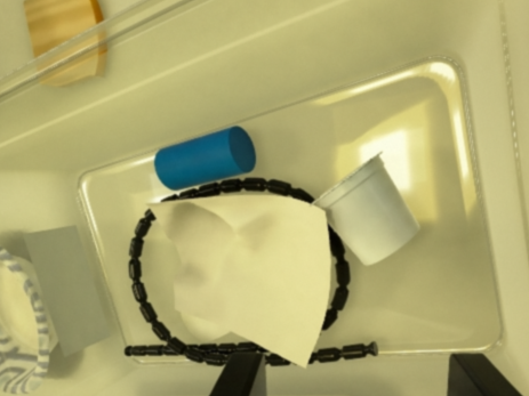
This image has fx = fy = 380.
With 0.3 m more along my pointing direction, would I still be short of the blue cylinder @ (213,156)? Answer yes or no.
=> No.
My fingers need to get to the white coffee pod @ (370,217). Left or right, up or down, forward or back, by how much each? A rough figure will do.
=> Right 0.02 m, up 0.03 m and forward 0.11 m.
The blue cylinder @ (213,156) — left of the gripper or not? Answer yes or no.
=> Yes.
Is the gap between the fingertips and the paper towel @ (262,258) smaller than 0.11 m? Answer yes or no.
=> No.
